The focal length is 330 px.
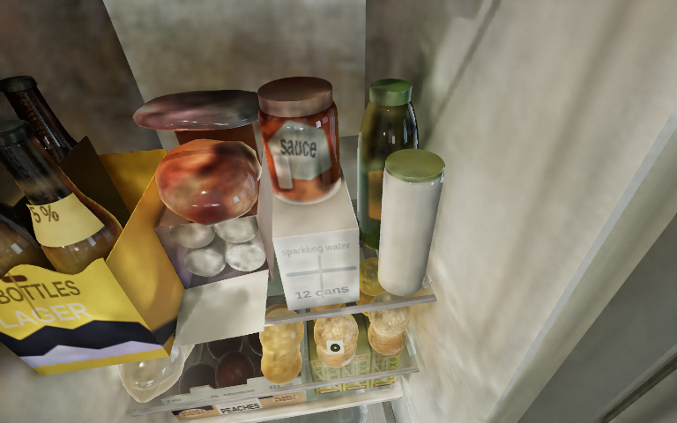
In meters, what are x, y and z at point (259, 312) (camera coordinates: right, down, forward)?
(-0.088, 0.113, 0.371)

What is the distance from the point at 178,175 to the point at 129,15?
1.367ft

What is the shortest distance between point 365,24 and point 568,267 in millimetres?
560

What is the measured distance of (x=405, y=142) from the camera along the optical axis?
0.35 m

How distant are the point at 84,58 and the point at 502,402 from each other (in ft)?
2.16

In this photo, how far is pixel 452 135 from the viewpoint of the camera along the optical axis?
1.015ft

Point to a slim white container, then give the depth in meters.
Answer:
[409,174], 0.288 meters

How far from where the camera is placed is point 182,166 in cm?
31.9

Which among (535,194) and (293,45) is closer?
(535,194)

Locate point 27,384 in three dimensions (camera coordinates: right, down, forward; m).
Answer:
(-0.299, 0.166, 0.318)

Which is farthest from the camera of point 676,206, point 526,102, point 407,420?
point 407,420

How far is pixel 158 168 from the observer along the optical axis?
336 millimetres

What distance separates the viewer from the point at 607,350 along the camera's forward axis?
1.036ft

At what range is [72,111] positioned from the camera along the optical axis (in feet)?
1.40

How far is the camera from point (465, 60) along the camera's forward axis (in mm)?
270

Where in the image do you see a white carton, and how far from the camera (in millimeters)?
[310,233], 312 millimeters

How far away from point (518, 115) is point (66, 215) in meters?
0.32

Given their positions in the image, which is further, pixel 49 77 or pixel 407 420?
pixel 407 420

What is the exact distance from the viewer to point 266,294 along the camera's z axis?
39.0cm
